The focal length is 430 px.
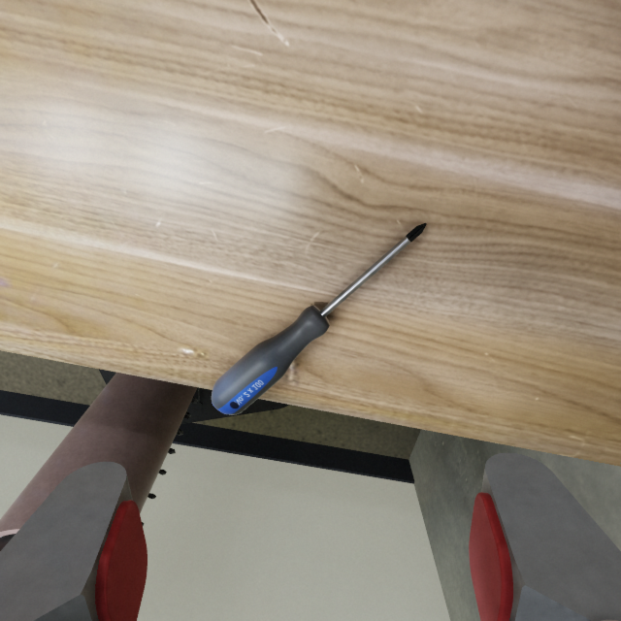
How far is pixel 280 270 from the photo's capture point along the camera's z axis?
32.2 cm

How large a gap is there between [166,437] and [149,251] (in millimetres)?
506

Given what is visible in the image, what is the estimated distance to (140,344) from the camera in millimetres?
353

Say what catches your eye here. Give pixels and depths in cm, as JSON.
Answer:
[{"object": "screwdriver", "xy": [246, 373], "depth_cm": 32.5}]

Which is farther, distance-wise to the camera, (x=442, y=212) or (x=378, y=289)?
(x=378, y=289)

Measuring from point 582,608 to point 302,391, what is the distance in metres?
0.287

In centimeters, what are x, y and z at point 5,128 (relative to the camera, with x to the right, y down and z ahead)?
(-20.2, -12.1, 28.6)

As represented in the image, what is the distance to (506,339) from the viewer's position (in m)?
0.342

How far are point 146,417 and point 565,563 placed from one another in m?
0.704

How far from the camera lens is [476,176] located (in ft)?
0.954

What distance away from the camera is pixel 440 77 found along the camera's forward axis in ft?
0.876

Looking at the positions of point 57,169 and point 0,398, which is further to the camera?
point 0,398

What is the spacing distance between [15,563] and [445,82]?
30.3 centimetres

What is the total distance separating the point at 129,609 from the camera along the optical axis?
4.50 inches

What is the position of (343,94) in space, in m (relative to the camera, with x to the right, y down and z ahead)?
(0.021, -0.136, 0.272)

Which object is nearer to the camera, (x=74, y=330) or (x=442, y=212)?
(x=442, y=212)

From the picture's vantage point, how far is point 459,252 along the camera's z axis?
313mm

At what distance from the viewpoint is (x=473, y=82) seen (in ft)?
0.879
